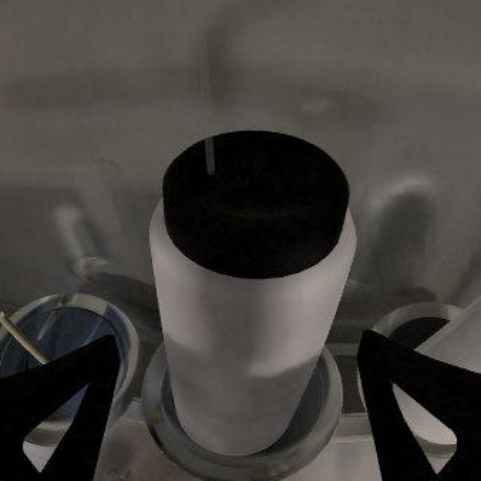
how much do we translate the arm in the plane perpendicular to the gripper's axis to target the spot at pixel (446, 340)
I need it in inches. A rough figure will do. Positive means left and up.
(-4, -1)
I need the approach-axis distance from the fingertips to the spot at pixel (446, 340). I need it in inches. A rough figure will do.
1
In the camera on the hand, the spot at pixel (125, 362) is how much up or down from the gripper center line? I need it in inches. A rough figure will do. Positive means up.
-4
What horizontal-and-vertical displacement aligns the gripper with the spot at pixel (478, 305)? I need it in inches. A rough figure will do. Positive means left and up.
(-4, +0)
